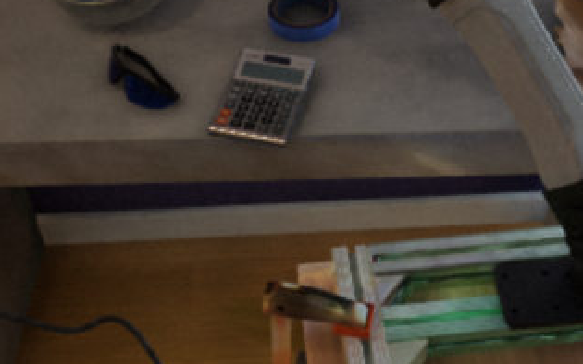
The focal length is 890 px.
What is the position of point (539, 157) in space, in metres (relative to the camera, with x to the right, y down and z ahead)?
(0.222, -0.021, 0.784)

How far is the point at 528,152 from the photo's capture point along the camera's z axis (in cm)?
111.3

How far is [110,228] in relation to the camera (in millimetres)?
1936

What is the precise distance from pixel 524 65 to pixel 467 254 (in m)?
0.223

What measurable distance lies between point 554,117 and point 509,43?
7.4cm

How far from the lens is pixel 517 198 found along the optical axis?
1.892m

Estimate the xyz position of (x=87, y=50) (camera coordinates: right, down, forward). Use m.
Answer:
(-0.278, -0.181, 1.225)

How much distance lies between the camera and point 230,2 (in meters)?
1.285

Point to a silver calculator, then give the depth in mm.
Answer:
(260, 108), 1107 mm

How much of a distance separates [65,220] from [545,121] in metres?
1.358

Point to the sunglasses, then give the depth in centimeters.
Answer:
(161, 93), 112.3 centimeters

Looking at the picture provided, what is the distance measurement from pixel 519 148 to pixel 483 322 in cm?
34.0

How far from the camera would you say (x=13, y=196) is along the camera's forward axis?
178.2 cm

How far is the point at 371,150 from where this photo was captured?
111.5 centimetres

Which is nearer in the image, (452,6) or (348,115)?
(452,6)

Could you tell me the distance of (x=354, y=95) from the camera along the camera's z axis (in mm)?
1140

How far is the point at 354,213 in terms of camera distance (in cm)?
191.5
